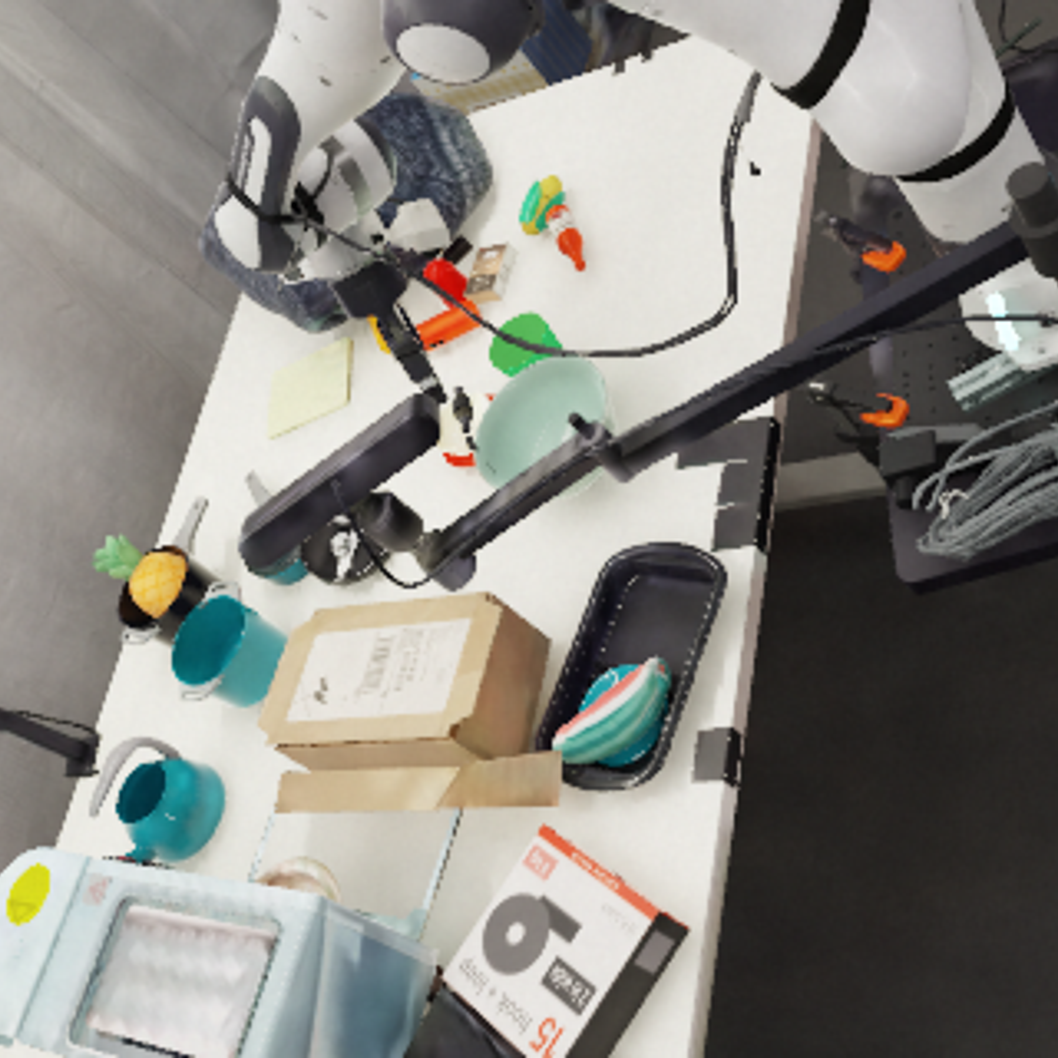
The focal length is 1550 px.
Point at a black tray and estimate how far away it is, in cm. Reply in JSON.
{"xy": [679, 576], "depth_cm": 153.0}
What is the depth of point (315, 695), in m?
1.562
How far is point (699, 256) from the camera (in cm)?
174.8
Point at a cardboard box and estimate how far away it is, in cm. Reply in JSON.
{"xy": [385, 679], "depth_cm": 152.2}
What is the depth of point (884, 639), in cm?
228.9
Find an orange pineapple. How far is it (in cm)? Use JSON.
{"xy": [153, 573], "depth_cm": 186.8}
